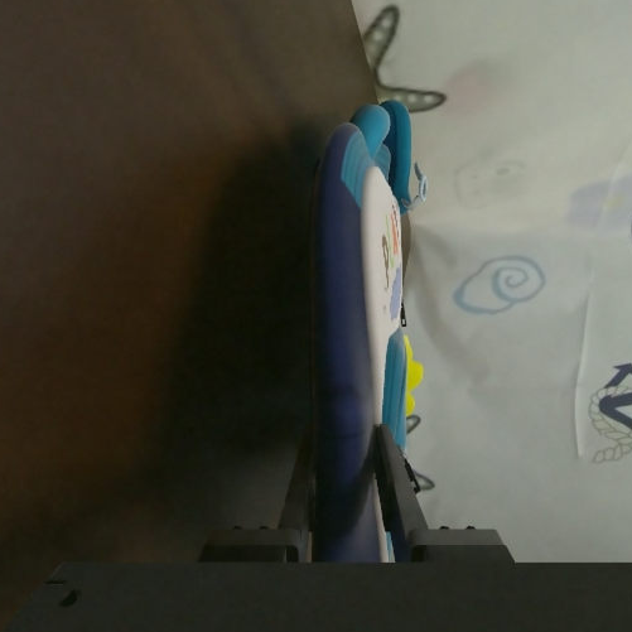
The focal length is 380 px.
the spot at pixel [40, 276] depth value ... 6 inches
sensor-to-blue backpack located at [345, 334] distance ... 6 inches
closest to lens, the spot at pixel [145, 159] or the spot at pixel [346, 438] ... the spot at pixel [346, 438]
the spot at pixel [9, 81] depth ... 5 inches
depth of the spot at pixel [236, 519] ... 10 inches
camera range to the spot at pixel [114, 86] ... 6 inches
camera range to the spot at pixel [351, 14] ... 14 inches
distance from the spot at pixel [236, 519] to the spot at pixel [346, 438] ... 7 inches
